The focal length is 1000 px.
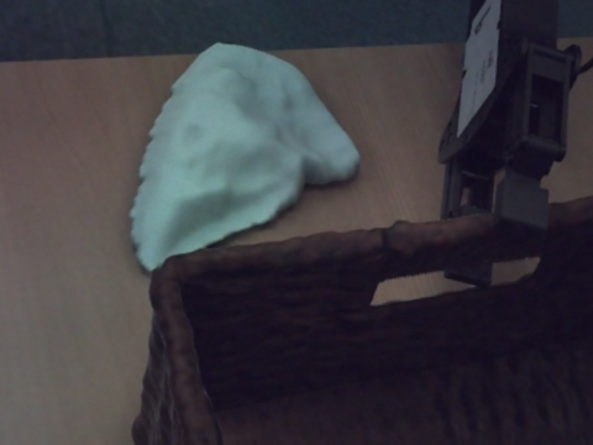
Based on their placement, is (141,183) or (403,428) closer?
(403,428)

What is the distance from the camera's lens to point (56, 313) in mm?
457

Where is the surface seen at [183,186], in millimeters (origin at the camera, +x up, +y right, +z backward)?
(18, -55, -484)

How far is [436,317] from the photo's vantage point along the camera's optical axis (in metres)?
0.424

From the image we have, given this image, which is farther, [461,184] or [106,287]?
[106,287]

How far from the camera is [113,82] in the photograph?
554 mm

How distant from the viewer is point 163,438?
14.43 inches

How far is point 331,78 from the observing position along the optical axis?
588mm

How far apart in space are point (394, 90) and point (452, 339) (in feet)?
0.633

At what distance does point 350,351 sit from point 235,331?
2.55 inches

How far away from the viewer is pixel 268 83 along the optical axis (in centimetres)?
54.9

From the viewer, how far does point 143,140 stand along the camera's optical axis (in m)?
0.531

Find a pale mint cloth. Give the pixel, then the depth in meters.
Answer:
(263, 137), 0.508 meters

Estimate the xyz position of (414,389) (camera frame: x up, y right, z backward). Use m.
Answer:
(-0.077, 0.054, -0.456)

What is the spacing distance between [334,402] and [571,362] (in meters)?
0.123

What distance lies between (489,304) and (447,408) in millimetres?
57

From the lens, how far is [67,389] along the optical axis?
0.435 meters

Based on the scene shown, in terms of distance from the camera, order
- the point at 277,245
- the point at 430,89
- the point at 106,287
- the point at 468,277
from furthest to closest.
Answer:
the point at 430,89 → the point at 106,287 → the point at 468,277 → the point at 277,245
